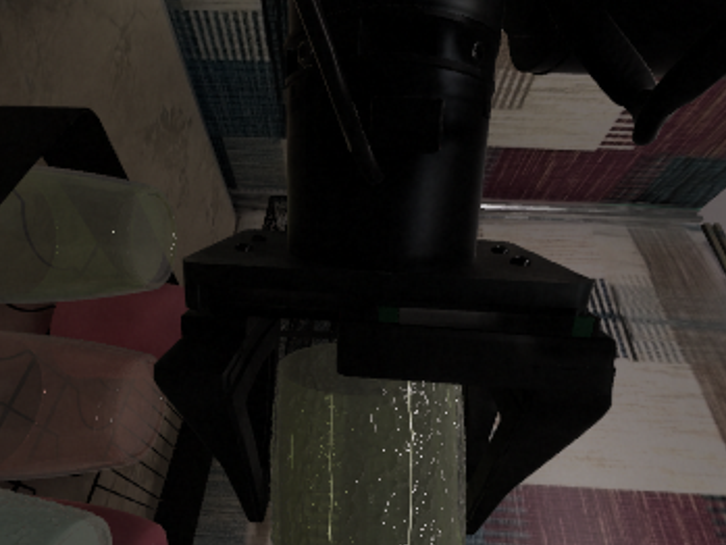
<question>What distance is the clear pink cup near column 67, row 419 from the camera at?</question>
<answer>Roughly 19 centimeters</answer>
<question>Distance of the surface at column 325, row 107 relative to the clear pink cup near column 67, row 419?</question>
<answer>Roughly 20 centimeters</answer>
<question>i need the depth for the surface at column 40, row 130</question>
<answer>Roughly 21 centimeters</answer>
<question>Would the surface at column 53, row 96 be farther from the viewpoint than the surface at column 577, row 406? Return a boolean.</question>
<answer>True</answer>
